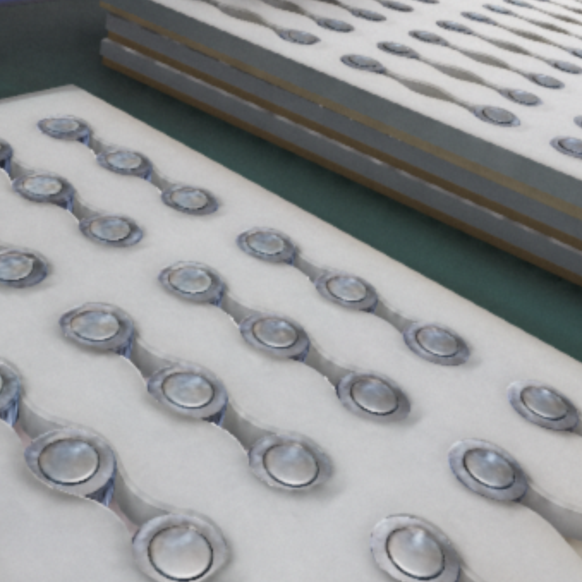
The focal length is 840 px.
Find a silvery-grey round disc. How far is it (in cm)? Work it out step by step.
Position in the image: (306, 462)
Edge pixels: (249, 461), (329, 461)
Apparent size = 329 - 249 = 80 px
Physical size ≈ 1.2 cm
Distance from the camera = focal length × physical size / apparent size = 840 × 1.2 / 80 = 12.6 cm
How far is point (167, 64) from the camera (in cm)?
24.4
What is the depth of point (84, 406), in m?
0.119
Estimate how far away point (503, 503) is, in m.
0.119
